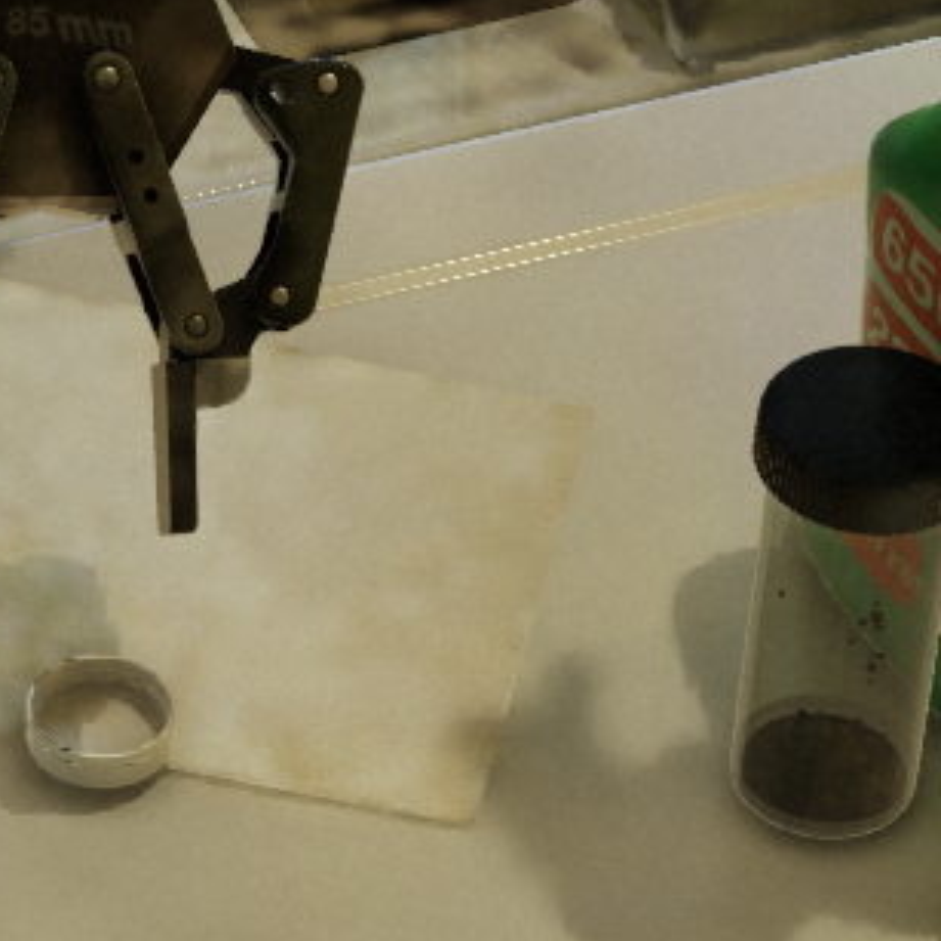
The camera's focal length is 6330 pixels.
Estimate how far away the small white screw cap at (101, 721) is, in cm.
147.4
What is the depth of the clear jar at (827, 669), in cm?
135.9
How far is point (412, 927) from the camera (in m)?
1.376
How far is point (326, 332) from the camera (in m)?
1.526
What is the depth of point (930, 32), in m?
1.767
